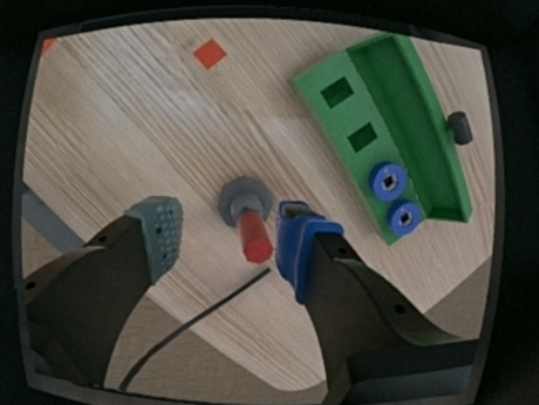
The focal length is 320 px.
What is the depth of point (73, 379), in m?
0.05
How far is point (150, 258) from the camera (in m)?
0.11
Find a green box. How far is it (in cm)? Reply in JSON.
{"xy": [437, 159], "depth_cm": 23.1}
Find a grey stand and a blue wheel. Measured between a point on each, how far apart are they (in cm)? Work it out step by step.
Grey stand: at (245, 196), depth ≈ 25.8 cm
Blue wheel: at (387, 177), depth ≈ 24.8 cm
Difference across the image ≈ 12.1 cm
Depth difference = 25.8 − 24.8 = 1.0 cm
Total distance = √(difference across the image² + depth difference²) = √(12.1² + 1.0²) = 12.1 cm
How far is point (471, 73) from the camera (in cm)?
24.3
